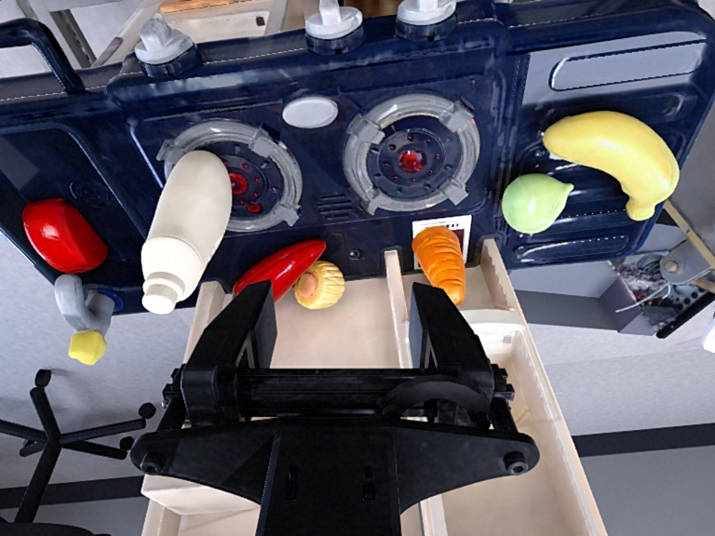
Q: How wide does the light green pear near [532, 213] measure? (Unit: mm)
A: Around 34 millimetres
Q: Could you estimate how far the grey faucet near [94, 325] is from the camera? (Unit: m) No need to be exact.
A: Around 0.32 metres
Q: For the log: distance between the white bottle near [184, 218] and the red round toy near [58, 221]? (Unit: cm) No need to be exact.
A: Around 15 centimetres
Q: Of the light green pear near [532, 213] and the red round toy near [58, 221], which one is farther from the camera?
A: The red round toy
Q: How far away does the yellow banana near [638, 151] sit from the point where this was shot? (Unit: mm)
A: Around 232 millimetres
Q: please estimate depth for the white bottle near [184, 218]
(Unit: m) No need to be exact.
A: Around 0.21 metres
